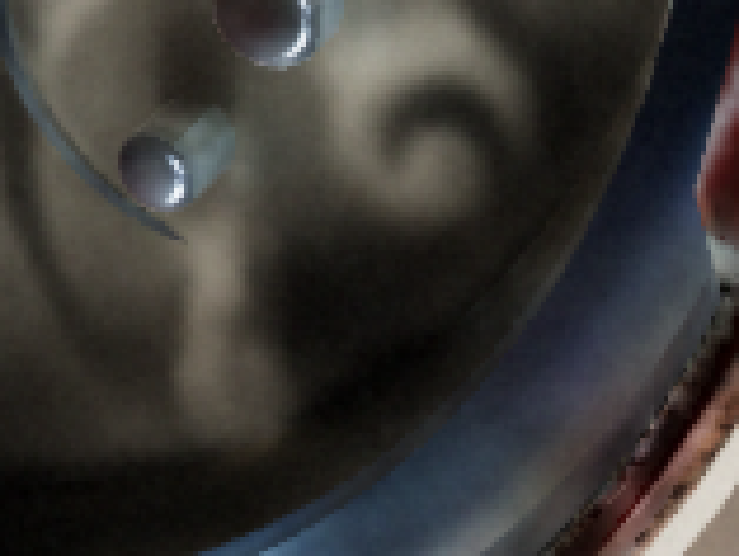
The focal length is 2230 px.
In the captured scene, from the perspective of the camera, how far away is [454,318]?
8.83 inches

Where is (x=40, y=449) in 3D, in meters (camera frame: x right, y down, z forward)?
(-0.037, 0.019, 0.258)

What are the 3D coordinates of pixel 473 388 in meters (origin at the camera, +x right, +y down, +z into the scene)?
(0.009, 0.010, 0.202)

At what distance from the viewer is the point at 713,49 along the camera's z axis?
0.570 feet

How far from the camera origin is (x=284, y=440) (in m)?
0.239

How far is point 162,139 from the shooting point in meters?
0.222

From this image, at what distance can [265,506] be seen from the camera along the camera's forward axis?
23.0 centimetres

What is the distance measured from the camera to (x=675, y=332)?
0.611 ft

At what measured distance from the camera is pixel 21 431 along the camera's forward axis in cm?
25.8

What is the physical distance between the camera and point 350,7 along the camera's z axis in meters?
0.216

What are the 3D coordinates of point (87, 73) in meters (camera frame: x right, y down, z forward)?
(-0.029, -0.021, 0.235)

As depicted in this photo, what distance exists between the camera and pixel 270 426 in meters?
0.241
